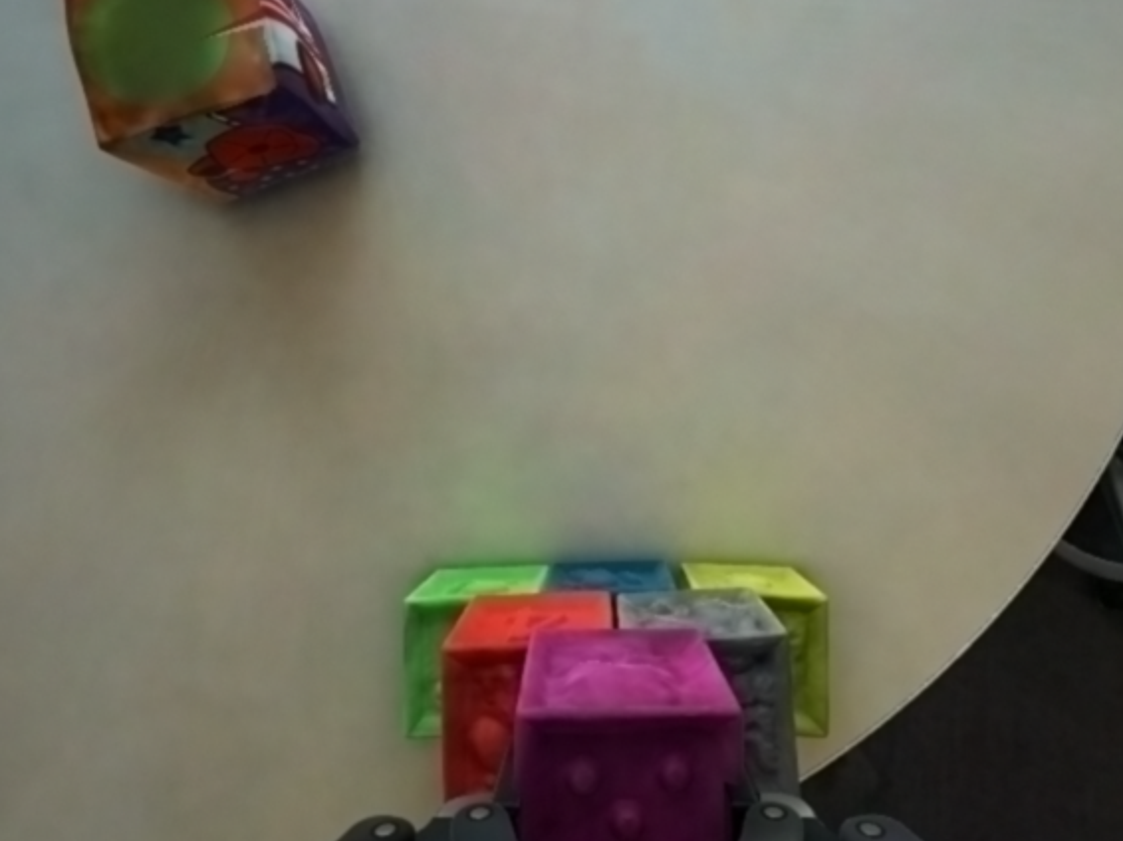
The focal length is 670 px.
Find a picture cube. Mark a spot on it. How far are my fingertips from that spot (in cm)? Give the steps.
Where the fingertips would meet: at (622, 764), depth ≈ 18.6 cm
Picture cube: at (165, 10), depth ≈ 26.4 cm
Forward = object depth - fingertip depth = 26.4 - 18.6 = 7.8 cm
Right of the fingertips ≈ -17.9 cm
Down from the fingertips ≈ -25.0 cm
Total distance = sqrt(forward^2 + right^2 + down^2) = sqrt(7.8^2 + (-17.9)^2 + (-25.0)^2) = 31.7 cm
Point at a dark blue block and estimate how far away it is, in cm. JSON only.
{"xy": [614, 582], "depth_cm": 28.8}
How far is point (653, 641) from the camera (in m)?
0.207
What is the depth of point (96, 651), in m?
0.317
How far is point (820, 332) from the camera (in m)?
0.331
